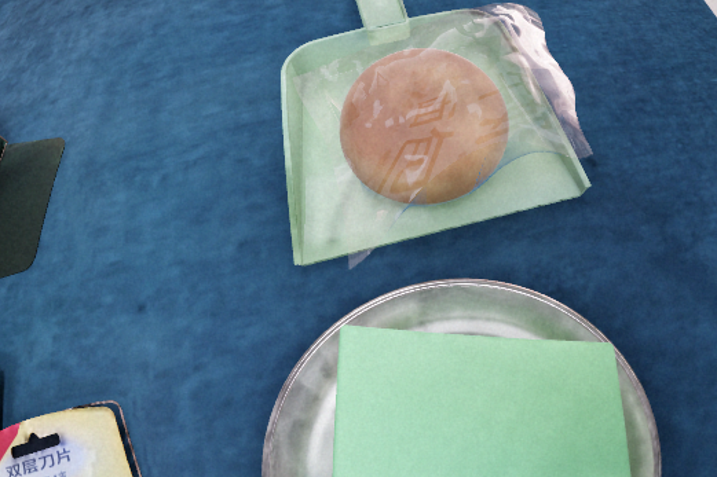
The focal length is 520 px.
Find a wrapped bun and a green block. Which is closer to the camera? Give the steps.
Wrapped bun: at (478, 73), depth ≈ 19.1 cm
Green block: at (505, 447), depth ≈ 10.7 cm
Comparison: 10.7 < 19.1
Closer to the camera: green block
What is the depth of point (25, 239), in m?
0.219
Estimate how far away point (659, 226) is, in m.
0.213
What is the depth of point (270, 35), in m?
0.275
